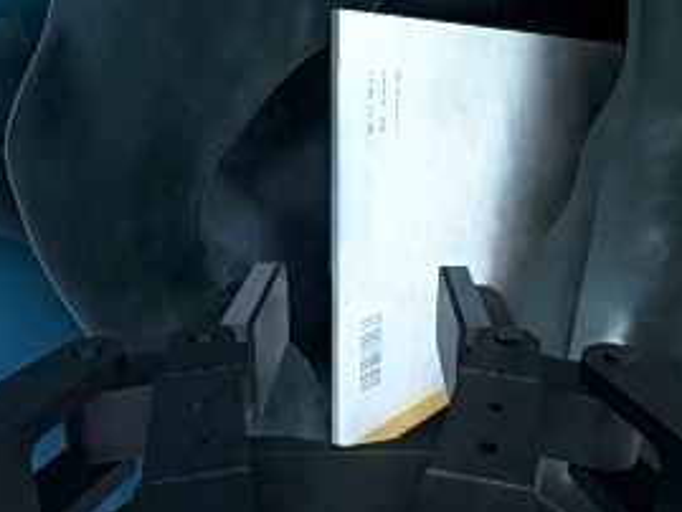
depth of point 599,465
A: 2.4 cm B: 6.6 cm C: 4.0 cm D: 10.8 cm
D

Depth reading at point 561,429?
A: 5.1 cm B: 10.8 cm
B

Tell me the distance from the viewpoint to point 302,409.
A: 20.9 cm B: 38.2 cm
A

camera-to-point 153,87 minus camera-to-point 26,391?
A: 11.6 cm B: 5.7 cm C: 23.7 cm D: 2.8 cm
B

If I'm looking through this camera, how far away is point 348,49?
A: 18.1 cm B: 34.5 cm
A

Point 599,465 to point 226,323, how far?
A: 7.3 cm B: 15.0 cm
A

How far is point 226,323 from me, looking through this camera?
A: 22.8 cm B: 12.4 cm
B

